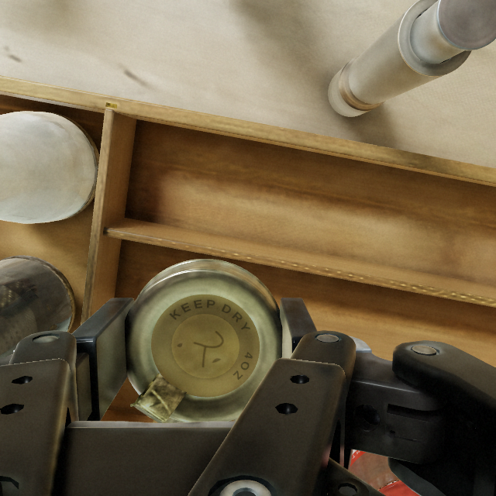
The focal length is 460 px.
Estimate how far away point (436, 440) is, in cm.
9.0
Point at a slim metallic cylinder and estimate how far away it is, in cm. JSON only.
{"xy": [377, 80], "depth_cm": 18.0}
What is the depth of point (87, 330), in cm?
11.2
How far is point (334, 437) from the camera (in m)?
0.073
